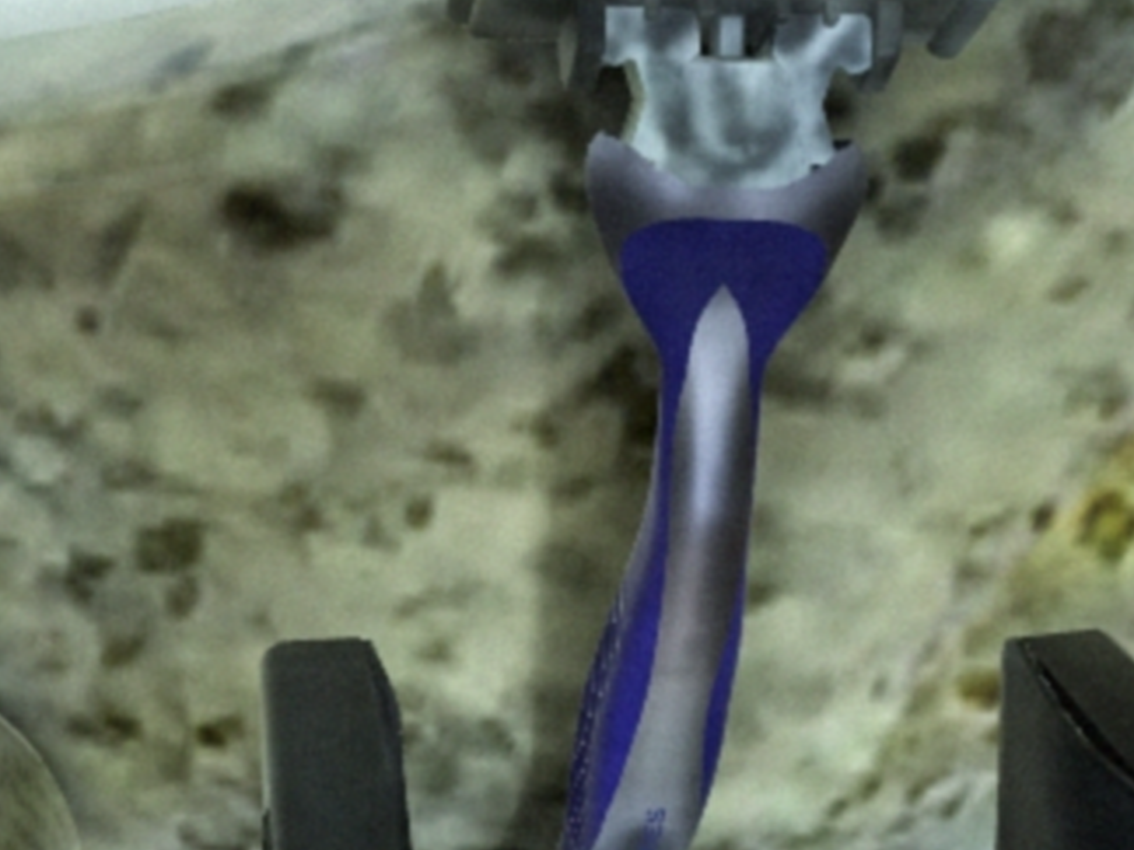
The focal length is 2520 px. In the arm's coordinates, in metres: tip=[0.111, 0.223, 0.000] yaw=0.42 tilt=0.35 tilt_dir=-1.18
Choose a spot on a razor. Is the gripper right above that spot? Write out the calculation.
Razor: at (733, 187)
Spot straight below the gripper: (579, 315)
Error right in the image ≈ 0.008 m
Error up in the image ≈ 0.023 m
Image right, in the arm's axes = (cos(yaw), sin(yaw)) = (cos(0.42), sin(0.42)) = (0.913, 0.408)
Image up, in the arm's axes = (-sin(yaw), cos(yaw)) = (-0.408, 0.913)
Move = error right × image right + error up × image up = 0.008 × (0.913, 0.408) + 0.023 × (-0.408, 0.913) = (-0.002, 0.024) m
New position = tip + move = (0.111, 0.223) + (-0.002, 0.024) = (0.109, 0.247) m
Length of the move = √((-0.002)² + 0.024²) = 0.024 m
Lined up (within 0.02 m)? 0.024 ≥ 0.02, so no
